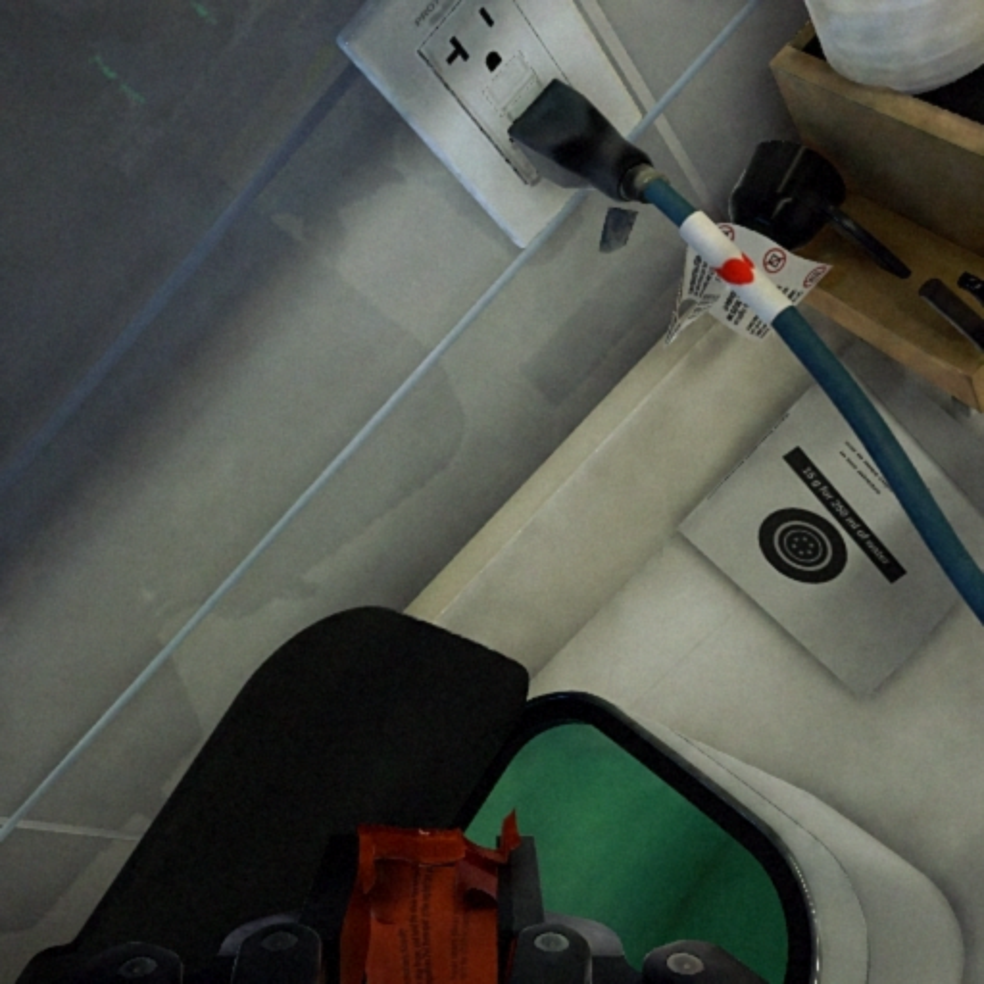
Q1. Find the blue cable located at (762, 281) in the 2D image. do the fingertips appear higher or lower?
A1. lower

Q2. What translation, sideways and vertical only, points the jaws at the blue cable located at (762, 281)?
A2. right 3.5 in, then up 5.1 in

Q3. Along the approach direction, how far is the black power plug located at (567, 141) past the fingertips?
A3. 5.5 in

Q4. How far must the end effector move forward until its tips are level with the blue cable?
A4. 3.9 in

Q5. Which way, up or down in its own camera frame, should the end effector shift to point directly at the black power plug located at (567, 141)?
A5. up

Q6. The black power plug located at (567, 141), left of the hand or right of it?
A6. right

